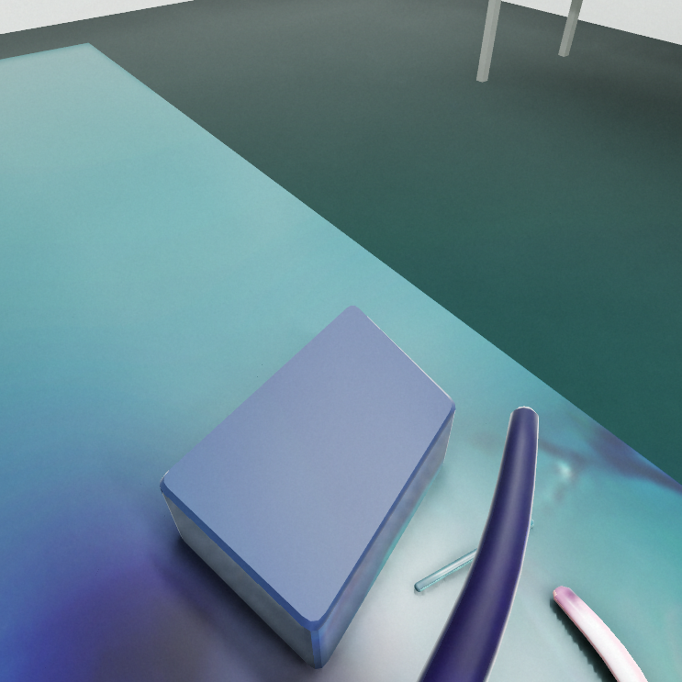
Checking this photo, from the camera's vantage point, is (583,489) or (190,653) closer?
(190,653)

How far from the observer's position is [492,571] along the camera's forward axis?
8.93 inches

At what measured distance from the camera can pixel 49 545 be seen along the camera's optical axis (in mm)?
313

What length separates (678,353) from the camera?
1434mm

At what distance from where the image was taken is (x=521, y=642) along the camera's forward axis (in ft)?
0.903

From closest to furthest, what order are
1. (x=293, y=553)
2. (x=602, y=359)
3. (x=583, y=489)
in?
(x=293, y=553), (x=583, y=489), (x=602, y=359)

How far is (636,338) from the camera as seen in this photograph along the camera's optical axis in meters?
1.479

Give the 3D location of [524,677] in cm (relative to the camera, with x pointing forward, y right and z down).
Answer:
(26.3, 9.0, 16.5)

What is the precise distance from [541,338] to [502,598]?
1347 mm

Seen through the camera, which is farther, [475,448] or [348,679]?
[475,448]

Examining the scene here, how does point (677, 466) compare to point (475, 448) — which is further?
point (677, 466)

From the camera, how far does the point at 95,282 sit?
50.2cm

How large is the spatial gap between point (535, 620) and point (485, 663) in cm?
9.0

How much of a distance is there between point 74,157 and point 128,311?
337 mm

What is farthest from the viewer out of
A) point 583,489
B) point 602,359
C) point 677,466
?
point 602,359

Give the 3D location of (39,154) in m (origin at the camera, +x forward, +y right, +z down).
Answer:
(0.701, -0.381, -0.234)

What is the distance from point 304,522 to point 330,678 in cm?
7.8

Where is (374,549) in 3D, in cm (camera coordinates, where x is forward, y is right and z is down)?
(26.6, 1.7, 10.2)

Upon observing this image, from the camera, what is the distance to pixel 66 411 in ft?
1.276

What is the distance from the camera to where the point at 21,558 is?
0.308 meters

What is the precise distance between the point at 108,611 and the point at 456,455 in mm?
224

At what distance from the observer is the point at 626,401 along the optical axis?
131.5 centimetres

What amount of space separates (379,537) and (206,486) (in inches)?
3.62
